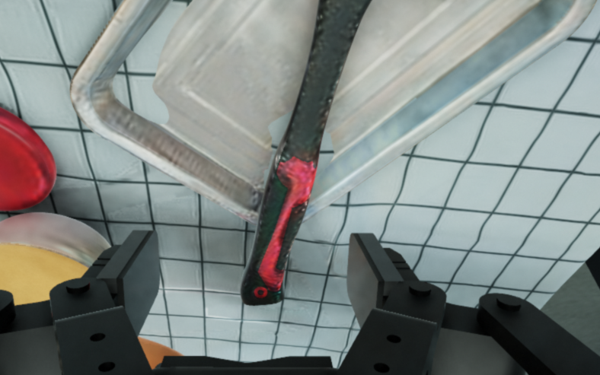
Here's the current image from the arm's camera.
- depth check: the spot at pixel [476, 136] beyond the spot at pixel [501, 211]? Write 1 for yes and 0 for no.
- 0
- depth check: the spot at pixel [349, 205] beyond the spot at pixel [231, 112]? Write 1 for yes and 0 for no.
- 1
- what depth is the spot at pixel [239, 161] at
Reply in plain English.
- The range from the camera to the spot at pixel [239, 161] is 32.7cm.
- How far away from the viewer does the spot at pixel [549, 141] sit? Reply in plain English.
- Measured from the camera, the spot at pixel [549, 141] is 32.0cm away.
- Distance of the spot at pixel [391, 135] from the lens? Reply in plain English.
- The depth of the spot at pixel [391, 135] is 30.0cm.
